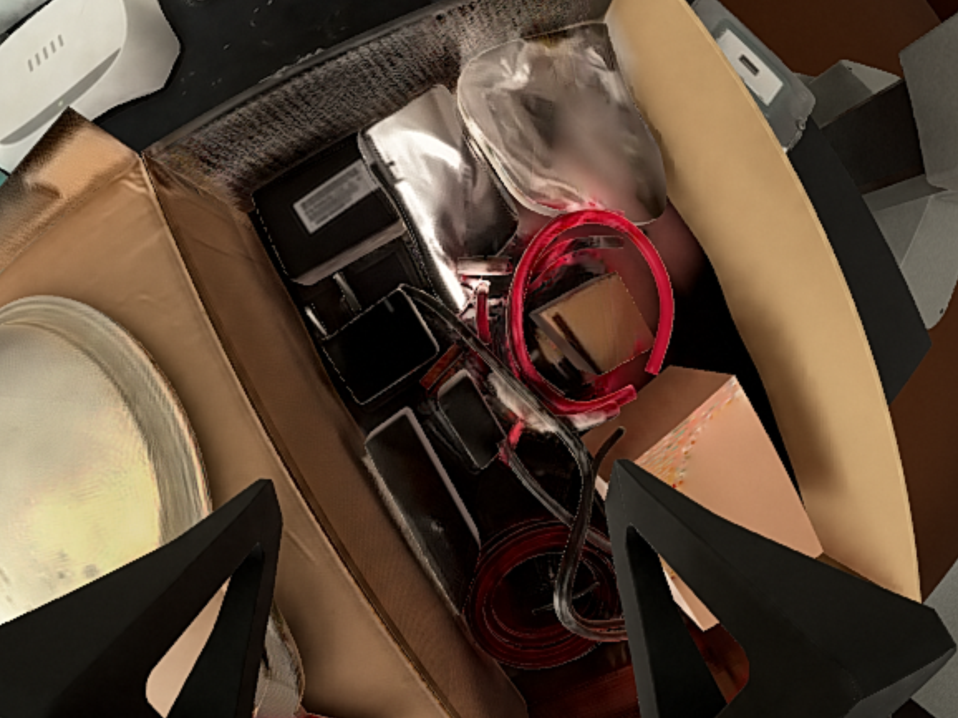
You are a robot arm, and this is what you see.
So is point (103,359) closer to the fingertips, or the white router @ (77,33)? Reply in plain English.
If you compare point (103,359) and the white router @ (77,33), the one nearest the gripper jaws is point (103,359).
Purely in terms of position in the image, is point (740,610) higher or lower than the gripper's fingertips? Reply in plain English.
Point (740,610) is lower in the image.
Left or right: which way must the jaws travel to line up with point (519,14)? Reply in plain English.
Relative to the gripper, point (519,14) is on the right.
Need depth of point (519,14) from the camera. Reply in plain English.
The distance between the lens and point (519,14) is 188 millimetres.
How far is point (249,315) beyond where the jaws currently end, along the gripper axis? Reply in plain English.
Counting only the direction the gripper points, point (249,315) is ahead of the jaw tips by 91 millimetres.
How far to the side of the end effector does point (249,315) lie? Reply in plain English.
Compared with the fingertips, point (249,315) sits off to the side by 72 millimetres to the left.
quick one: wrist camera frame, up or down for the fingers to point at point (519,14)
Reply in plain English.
To face point (519,14) head-on, the arm should shift in its camera frame up.
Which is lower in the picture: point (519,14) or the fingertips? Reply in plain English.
In the picture, the fingertips appear lower than point (519,14).
